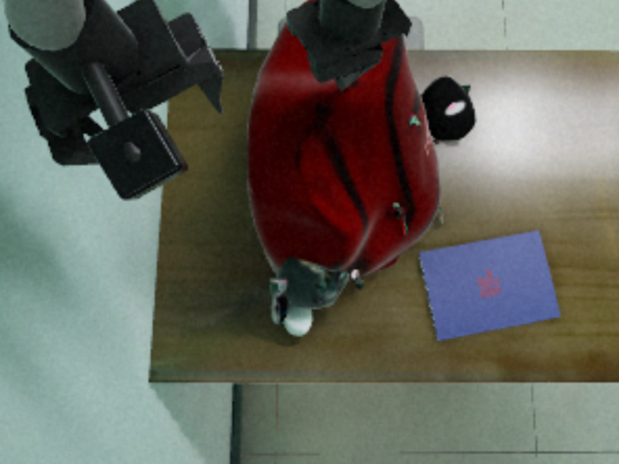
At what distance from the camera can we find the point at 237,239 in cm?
82.0

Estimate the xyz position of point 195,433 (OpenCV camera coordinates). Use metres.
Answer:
(-0.240, 0.434, 1.041)

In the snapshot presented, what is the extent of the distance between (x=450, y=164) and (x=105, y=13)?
65.1cm

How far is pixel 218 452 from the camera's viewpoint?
1.23 meters

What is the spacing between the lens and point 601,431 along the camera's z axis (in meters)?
1.41

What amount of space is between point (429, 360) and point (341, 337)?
150 millimetres

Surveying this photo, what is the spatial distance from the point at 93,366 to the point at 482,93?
0.76m

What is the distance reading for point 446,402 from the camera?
1449 mm

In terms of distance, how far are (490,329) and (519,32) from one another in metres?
1.32

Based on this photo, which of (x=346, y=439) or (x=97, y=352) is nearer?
(x=97, y=352)

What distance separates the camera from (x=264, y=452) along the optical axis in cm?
145.9

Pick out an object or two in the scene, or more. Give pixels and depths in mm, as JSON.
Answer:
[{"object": "blue notebook", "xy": [519, 262], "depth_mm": 776}, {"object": "red backpack", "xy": [310, 174], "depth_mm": 560}]

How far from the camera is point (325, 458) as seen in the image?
1445 mm

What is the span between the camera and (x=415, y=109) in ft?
2.11

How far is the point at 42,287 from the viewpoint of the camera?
1.714ft

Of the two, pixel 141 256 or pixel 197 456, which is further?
pixel 197 456

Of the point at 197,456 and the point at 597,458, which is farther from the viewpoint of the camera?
the point at 597,458

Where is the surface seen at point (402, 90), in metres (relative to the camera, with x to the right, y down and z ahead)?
(0.125, -0.187, 0.607)
